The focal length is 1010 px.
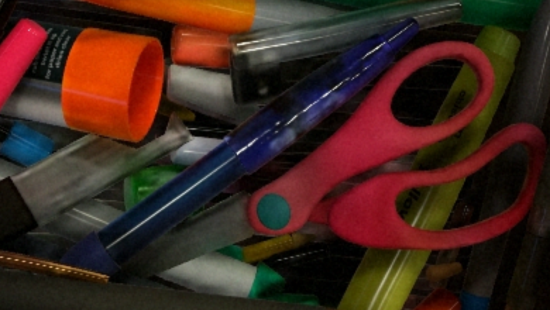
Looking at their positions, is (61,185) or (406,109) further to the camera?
(406,109)

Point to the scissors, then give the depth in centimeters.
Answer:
(341, 158), 25.9 centimeters

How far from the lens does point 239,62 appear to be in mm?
257

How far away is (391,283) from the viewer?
0.883 ft

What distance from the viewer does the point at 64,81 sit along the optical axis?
0.800 ft

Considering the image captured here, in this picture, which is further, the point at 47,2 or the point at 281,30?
the point at 47,2

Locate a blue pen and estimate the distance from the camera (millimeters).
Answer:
(294, 121), 252 millimeters

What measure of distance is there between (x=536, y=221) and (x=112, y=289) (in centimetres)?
10.9

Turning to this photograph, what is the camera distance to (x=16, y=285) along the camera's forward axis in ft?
0.750

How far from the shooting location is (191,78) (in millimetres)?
269

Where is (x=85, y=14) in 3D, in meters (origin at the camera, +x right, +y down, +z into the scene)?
(-0.058, -0.043, 0.304)

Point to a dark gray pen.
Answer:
(50, 289)

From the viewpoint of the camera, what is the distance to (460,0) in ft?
0.884

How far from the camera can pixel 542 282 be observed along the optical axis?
0.277 meters

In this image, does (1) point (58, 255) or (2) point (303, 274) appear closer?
(1) point (58, 255)

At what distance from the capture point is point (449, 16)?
26.9cm

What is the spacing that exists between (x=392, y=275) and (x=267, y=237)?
50mm

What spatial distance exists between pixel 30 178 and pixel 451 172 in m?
0.108

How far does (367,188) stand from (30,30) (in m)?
0.093

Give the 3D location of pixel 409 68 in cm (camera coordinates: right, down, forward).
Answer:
(3.4, -2.2, 25.8)
